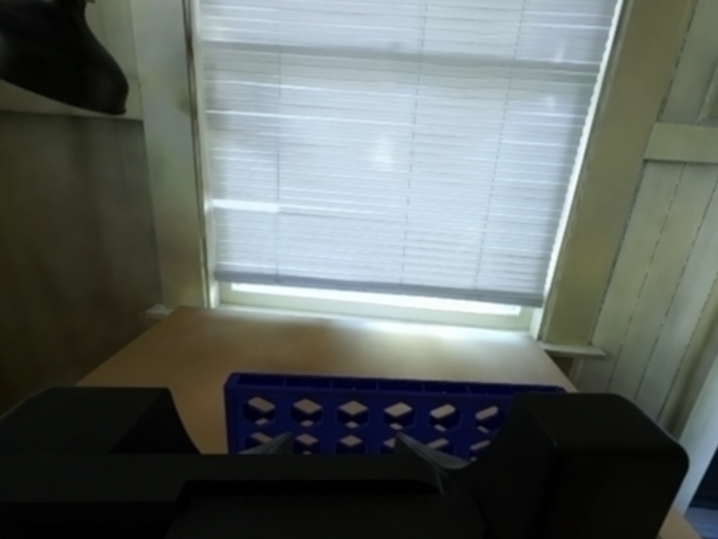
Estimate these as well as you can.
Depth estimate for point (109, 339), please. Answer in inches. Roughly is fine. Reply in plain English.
From the viewpoint of this photo, point (109, 339) is 37 inches away.
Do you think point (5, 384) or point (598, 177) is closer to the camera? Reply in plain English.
Looking at point (5, 384) and point (598, 177), what sits nearer the lens is point (598, 177).
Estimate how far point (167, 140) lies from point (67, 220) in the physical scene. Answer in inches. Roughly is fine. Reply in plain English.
A straight line from point (67, 220) to point (167, 140) would be 15 inches long.
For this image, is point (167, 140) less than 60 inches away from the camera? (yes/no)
yes
